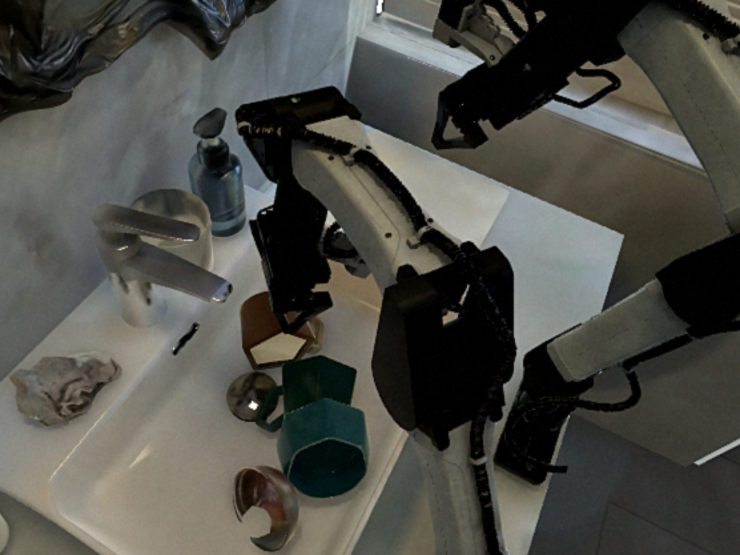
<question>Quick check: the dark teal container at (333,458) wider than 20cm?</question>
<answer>no</answer>
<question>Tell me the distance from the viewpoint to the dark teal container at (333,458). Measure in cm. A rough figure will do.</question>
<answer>67cm</answer>
